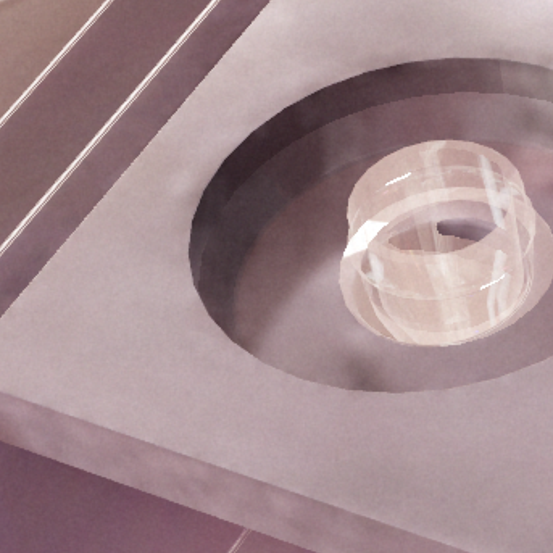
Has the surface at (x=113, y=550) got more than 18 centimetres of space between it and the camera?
Yep
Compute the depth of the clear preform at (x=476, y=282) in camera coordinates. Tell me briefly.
Around 40.4 centimetres.
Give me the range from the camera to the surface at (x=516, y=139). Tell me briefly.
About 43.5 centimetres from the camera.
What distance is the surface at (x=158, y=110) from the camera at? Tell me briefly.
Looks like 44.3 centimetres.
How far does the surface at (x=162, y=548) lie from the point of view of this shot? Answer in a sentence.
I'd estimate 46.3 centimetres.
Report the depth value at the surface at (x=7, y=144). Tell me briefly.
Depth: 46.3 centimetres.
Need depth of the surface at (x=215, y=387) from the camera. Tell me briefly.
Estimated at 39.3 centimetres.
